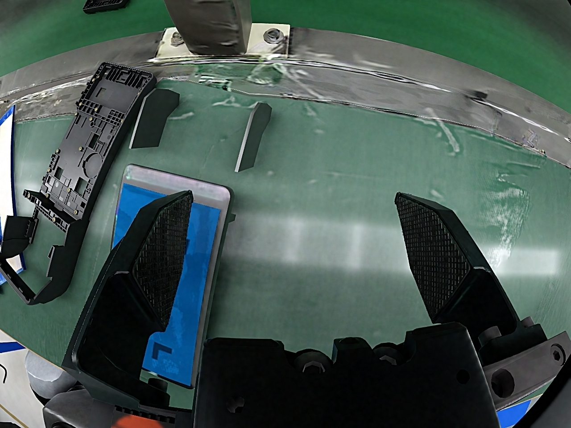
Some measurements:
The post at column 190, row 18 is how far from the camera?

0.149 meters.

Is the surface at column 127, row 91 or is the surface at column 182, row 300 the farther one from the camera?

The surface at column 127, row 91.

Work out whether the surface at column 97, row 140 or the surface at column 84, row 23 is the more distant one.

The surface at column 84, row 23.

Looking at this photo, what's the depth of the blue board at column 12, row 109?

0.198 meters.

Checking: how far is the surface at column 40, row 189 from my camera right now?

0.183 meters.

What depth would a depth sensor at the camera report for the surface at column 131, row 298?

0.060 meters.

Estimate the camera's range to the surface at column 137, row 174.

0.152 meters.

